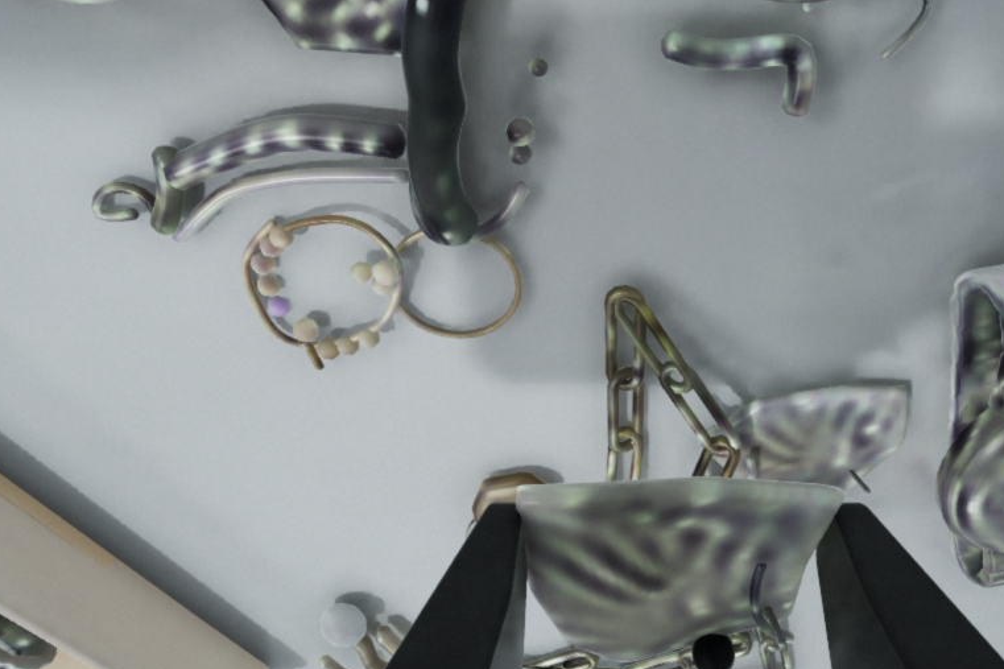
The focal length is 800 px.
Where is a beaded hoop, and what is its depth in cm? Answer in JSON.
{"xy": [393, 271], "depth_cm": 12.6}
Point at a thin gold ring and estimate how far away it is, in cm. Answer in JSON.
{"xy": [461, 335], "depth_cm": 13.9}
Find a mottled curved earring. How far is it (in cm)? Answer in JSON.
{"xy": [174, 180], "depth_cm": 11.7}
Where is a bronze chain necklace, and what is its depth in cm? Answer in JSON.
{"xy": [693, 382], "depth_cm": 14.0}
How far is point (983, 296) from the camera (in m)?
0.133
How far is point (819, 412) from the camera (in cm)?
14.9
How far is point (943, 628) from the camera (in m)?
0.076
